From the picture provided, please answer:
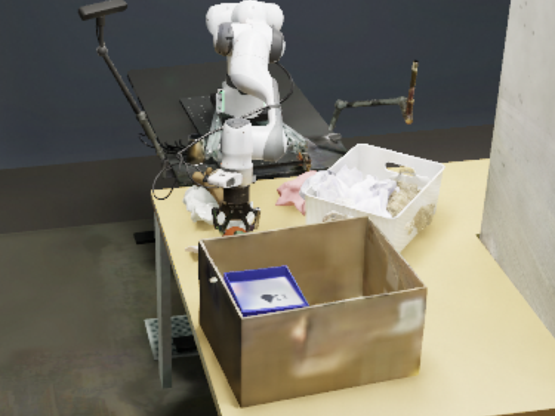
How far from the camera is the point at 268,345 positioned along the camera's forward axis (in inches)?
105.90

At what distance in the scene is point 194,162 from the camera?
150.96 inches

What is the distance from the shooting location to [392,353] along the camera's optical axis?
2.830m

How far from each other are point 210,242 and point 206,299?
0.483 feet

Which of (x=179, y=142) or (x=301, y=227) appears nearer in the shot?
(x=301, y=227)

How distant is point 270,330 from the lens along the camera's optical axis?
266.9 centimetres

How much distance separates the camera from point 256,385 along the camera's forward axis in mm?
2739

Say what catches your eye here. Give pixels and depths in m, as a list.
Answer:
- brown cardboard box (376,335): 2.783 m

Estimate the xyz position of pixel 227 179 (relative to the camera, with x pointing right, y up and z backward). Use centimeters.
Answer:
(-13.9, 7.8, -319.8)

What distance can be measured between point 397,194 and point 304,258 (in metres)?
0.497

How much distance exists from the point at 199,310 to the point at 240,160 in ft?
1.489

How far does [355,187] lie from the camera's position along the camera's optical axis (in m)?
3.393

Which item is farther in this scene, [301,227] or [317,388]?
[301,227]

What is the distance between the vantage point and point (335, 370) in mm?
2797

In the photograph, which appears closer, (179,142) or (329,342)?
(329,342)

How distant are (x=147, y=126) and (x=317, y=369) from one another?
1280 mm

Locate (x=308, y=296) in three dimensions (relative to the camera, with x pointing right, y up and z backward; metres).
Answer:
(0.083, -0.238, -3.125)

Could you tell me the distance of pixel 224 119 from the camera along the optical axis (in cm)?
397.2
